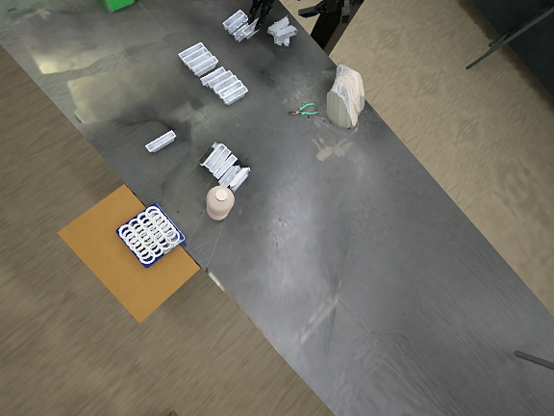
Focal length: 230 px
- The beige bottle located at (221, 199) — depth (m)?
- 0.742 m.
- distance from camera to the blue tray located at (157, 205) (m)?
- 0.979 m.
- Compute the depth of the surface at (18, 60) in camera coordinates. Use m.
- 0.906 m.
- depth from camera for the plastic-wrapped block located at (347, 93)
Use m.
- 1.234 m.
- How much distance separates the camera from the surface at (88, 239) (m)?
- 0.886 m.
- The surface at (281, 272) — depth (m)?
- 1.099 m.
